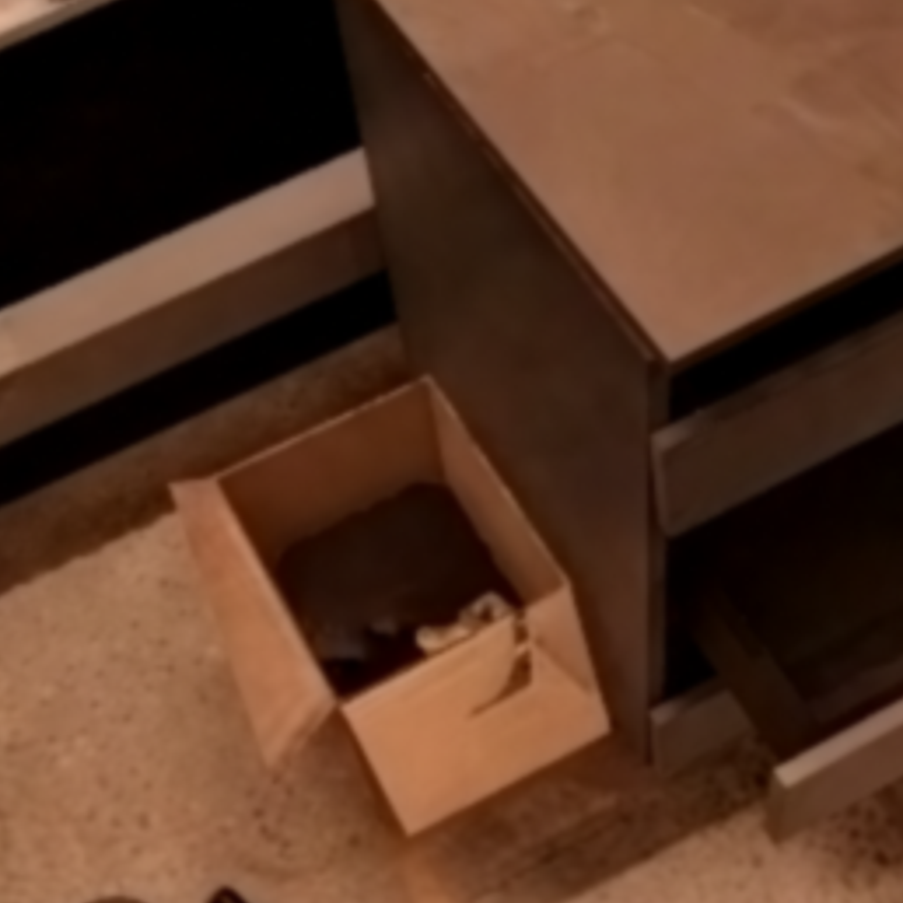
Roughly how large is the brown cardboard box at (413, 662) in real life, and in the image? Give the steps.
True size ≈ 43.7 cm
Edge pixels: (315, 427), (472, 802)
Size in the image = √((472 − 315)² + (802 − 427)²) = 407 px
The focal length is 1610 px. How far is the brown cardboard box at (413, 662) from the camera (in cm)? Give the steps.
Depth = focal length × true size ÷ size in the image = 1610 × 43.7 ÷ 407 = 172.9 cm
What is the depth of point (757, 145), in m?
1.270
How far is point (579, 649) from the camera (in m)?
1.657
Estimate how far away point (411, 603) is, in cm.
182.1
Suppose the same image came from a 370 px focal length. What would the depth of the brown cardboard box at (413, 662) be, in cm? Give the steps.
Depth = focal length × true size ÷ size in the image = 370 × 43.7 ÷ 407 = 39.7 cm
